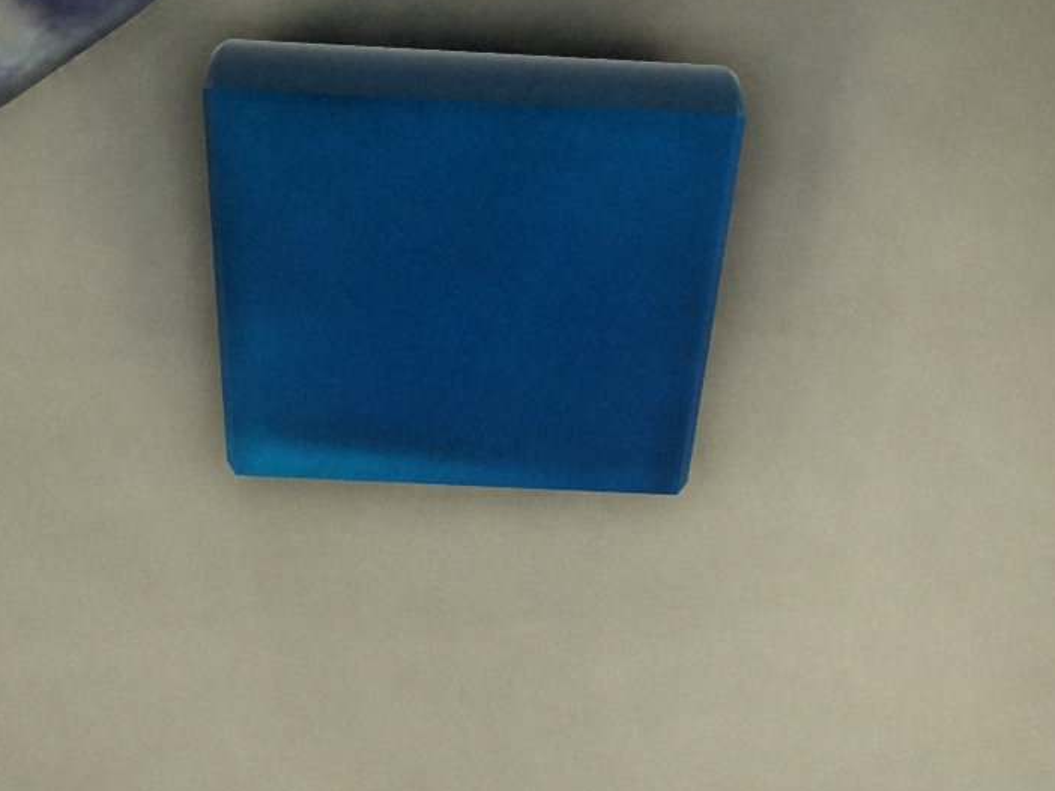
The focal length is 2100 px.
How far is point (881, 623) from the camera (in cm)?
15.4
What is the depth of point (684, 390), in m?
0.125
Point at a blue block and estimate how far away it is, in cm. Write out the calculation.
Position in the image: (377, 318)
Edge pixels: (213, 256), (719, 283)
Apparent span = sqrt((719 - 213)^2 + (283 - 256)^2) = 507 px
Real span: about 2.8 cm
Distance from the camera = focal length * real span / apparent span = 2100 * 2.8 / 507 = 11.6 cm
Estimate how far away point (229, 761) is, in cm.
16.2
